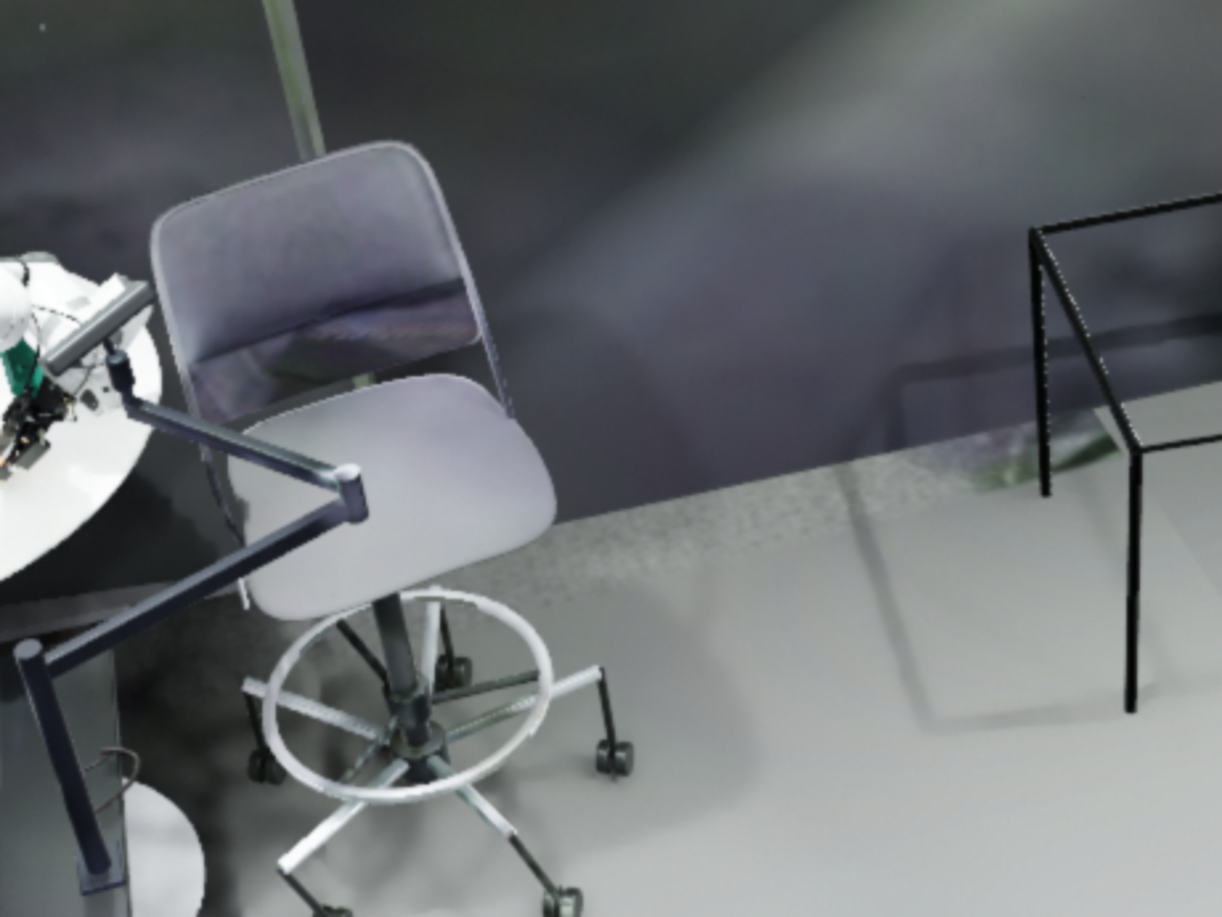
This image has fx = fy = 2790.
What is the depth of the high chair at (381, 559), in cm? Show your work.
True size ≈ 48.8 cm
Endpoints: (254, 598), (556, 506)
Size in pixels = √((556 − 254)² + (598 − 506)²) = 316 px
Depth = focal length × true size / size in pixels = 2790 × 48.8 / 316 = 430.9 cm
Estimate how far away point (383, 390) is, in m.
4.641
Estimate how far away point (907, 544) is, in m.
5.280
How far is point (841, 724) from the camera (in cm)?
492.6
